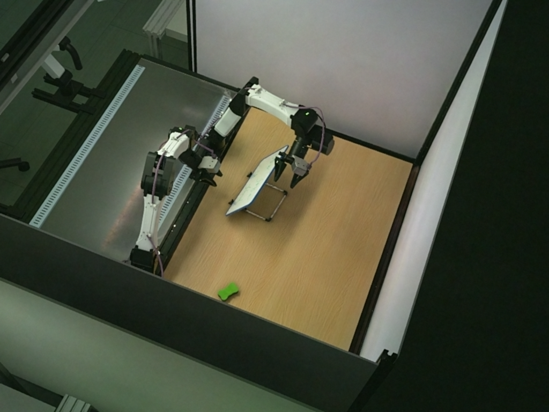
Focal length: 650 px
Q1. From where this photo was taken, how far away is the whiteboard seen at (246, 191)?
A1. 7.9 ft

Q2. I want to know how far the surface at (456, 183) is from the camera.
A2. 11.6 ft

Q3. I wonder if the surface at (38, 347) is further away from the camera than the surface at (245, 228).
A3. nope

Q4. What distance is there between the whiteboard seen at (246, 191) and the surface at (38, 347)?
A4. 3.3 ft

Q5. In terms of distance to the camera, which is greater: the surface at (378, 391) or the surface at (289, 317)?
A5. the surface at (378, 391)

